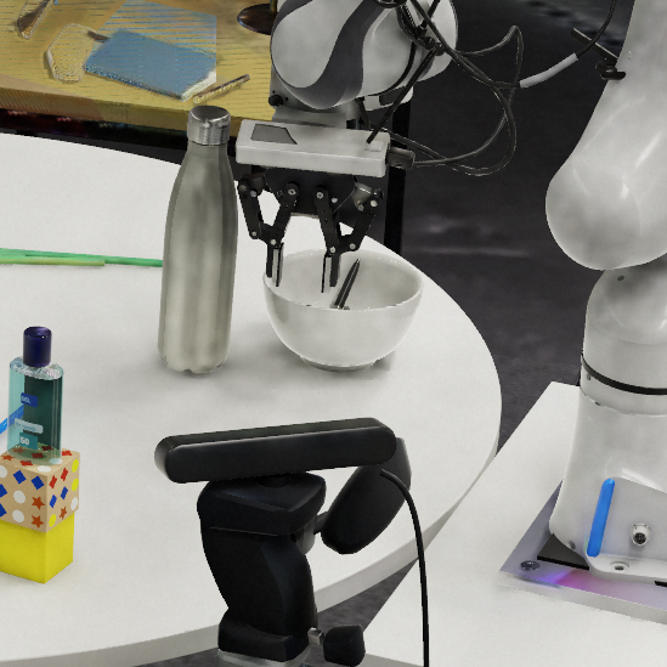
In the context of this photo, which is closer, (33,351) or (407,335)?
(33,351)

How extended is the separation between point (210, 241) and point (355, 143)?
0.222 metres

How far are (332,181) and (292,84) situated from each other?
20.2cm

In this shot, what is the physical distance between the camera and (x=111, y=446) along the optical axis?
3.510 meters

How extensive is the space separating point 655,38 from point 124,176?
3.529 feet

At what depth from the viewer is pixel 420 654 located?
3196mm

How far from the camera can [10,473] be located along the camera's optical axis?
127.17 inches

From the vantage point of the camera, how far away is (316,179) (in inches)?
139.50

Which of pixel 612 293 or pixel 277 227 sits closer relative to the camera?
pixel 612 293

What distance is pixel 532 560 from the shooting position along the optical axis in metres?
3.332

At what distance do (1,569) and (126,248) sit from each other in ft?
2.365

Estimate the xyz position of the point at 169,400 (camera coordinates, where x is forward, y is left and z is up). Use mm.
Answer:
(3608, 153, -62)

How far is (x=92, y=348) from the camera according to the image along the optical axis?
370.4 cm

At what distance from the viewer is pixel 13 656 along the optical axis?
10.311 ft

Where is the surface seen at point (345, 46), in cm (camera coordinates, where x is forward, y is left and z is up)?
(332.1, -1.0, 24.5)

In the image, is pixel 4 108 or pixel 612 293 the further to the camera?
pixel 4 108

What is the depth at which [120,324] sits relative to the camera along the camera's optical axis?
3757 millimetres

